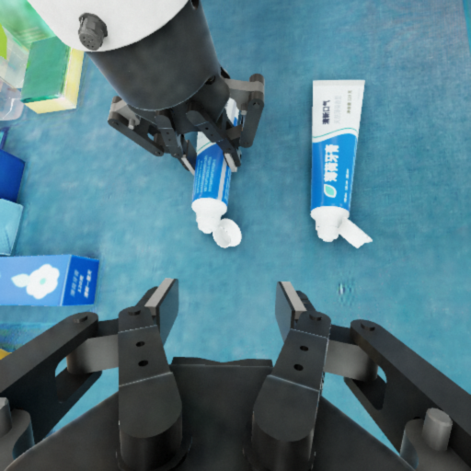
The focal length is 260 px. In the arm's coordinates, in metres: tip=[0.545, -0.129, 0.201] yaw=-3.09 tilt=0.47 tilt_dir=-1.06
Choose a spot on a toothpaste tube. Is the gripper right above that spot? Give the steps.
Toothpaste tube: at (343, 120)
Going straight down, the gripper lands at: (258, 296)
Offset right in the image: about 0.094 m
Offset up in the image: about 0.188 m
Image right, in the arm's axes = (cos(yaw), sin(yaw)) = (cos(-3.09), sin(-3.09)) = (-0.999, -0.052)
Image up, in the arm's axes = (-sin(yaw), cos(yaw)) = (0.052, -0.999)
Move = offset right * image right + offset up * image up = 0.094 * (-0.999, -0.052) + 0.188 * (0.052, -0.999) = (-0.084, -0.193) m
New position = tip + move = (0.545, -0.129) + (-0.084, -0.193) = (0.461, -0.322) m
Length of the move = sqrt((-0.084)^2 + (-0.193)^2) = 0.210 m
Lined up (within 0.02 m)? 0.210 >= 0.02, so no
